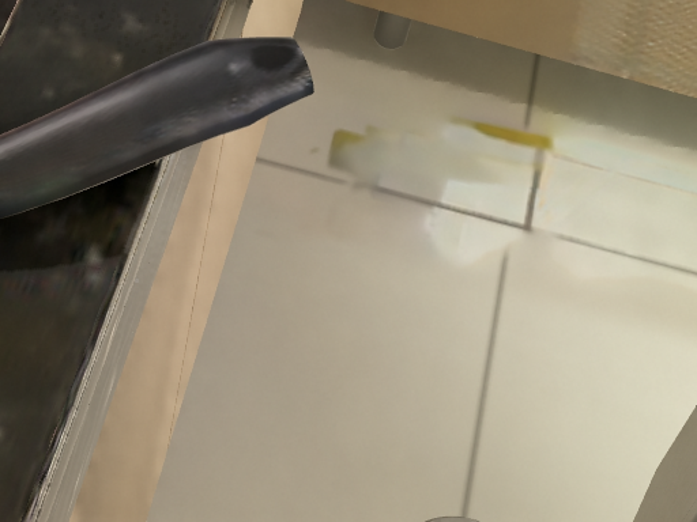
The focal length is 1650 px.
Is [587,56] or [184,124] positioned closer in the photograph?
[184,124]

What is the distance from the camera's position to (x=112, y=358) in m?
0.471

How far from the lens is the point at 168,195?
504 millimetres

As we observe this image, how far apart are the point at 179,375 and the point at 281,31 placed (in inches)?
12.57

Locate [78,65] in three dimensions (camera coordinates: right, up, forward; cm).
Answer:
(-7.8, 5.6, 47.5)

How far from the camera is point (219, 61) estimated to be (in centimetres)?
44.4

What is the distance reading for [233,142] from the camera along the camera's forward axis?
1085 millimetres

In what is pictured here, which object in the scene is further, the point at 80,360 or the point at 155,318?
the point at 155,318

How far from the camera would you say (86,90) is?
1.542ft

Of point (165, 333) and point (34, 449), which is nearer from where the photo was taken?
point (34, 449)

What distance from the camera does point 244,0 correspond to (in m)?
0.584

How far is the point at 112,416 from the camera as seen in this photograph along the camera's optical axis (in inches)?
29.03

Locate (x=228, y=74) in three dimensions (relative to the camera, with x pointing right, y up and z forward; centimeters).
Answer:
(-3.2, 5.0, 44.2)

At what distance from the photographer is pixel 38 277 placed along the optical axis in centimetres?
42.7

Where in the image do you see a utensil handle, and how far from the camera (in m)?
(75, 142), 0.428 m

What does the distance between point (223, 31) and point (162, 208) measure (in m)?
0.070

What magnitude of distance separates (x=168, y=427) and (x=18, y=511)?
80.8 centimetres

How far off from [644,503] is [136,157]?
372 millimetres
